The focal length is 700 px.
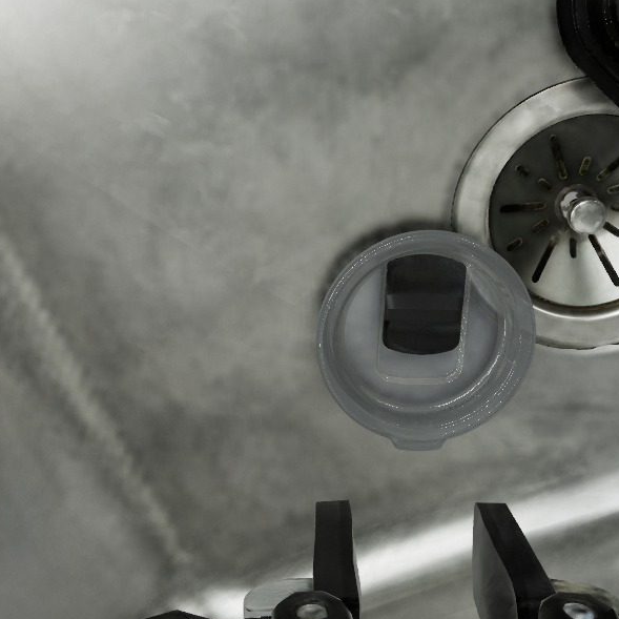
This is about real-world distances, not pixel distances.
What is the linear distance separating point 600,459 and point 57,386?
0.791ft

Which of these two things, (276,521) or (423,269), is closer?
(423,269)

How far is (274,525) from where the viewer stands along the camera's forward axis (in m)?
0.342

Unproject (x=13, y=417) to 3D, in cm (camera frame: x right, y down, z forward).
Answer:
(-12.0, 4.3, 29.3)

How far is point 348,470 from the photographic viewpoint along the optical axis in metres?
0.330

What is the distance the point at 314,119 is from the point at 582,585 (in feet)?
0.637

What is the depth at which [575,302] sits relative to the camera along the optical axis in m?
0.305

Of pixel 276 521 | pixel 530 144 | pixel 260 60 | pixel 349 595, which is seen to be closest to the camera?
pixel 349 595

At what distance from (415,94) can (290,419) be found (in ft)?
0.499

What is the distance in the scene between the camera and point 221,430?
324 millimetres

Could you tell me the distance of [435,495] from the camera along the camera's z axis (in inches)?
13.05

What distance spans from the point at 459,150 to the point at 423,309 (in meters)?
0.066

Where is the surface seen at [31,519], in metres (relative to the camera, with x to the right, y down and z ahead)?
(-0.109, 0.082, 0.289)

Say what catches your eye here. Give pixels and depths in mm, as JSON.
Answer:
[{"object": "clear lid", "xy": [428, 347], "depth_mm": 294}]

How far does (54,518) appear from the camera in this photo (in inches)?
11.81

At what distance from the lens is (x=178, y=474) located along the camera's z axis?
334mm

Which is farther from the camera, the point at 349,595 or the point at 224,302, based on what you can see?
the point at 224,302

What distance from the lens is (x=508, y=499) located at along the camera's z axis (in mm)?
327
